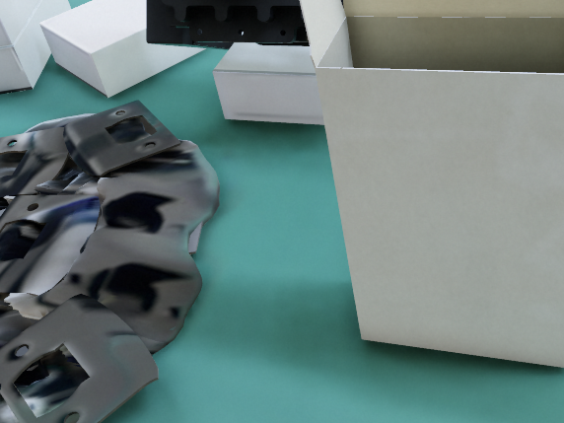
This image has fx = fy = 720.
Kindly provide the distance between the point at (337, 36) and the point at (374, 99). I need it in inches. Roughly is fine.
Around 1 in.

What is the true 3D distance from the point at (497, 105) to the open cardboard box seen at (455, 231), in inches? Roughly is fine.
Around 2 in.

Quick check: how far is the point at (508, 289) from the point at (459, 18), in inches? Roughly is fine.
Around 3 in.

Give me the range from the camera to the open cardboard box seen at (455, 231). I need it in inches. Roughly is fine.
Around 8 in.

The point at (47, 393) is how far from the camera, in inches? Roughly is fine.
Around 10 in.

